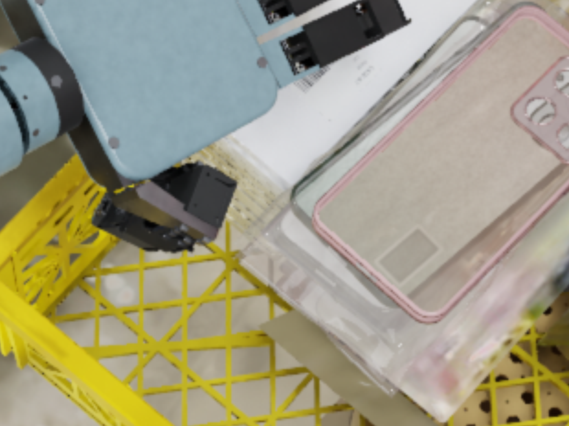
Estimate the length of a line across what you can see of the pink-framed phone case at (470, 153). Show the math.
Real span ≈ 8.4 cm
Edges: (419, 102), (539, 221)
Span in the image = √((539 − 419)² + (221 − 102)²) = 169 px
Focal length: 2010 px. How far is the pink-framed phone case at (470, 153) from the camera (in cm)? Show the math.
Distance from the camera = focal length × real span ÷ span in the image = 2010 × 8.4 ÷ 169 = 99.9 cm
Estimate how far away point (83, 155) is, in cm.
85.5
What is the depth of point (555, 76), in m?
1.004
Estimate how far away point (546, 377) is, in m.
1.081
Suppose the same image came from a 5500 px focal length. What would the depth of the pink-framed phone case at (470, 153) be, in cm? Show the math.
Distance from the camera = focal length × real span ÷ span in the image = 5500 × 8.4 ÷ 169 = 273.4 cm
